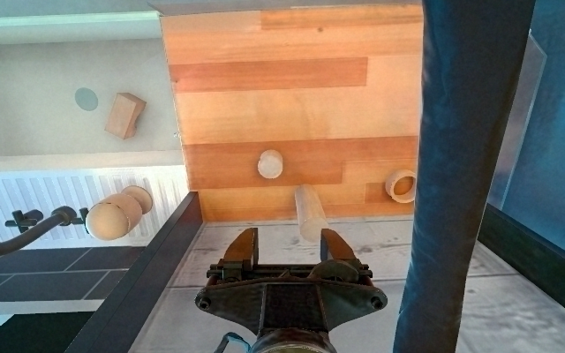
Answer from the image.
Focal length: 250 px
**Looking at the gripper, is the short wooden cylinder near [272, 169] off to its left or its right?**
left

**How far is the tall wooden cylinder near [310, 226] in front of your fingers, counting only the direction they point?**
approximately 4.5 centimetres

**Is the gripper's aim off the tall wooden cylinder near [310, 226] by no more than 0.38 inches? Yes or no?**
no

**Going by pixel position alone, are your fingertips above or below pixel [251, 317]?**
above

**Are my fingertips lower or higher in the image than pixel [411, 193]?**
lower

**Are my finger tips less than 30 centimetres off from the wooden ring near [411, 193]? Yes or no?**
yes

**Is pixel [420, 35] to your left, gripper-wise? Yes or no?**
no

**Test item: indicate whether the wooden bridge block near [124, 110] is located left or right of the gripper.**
left

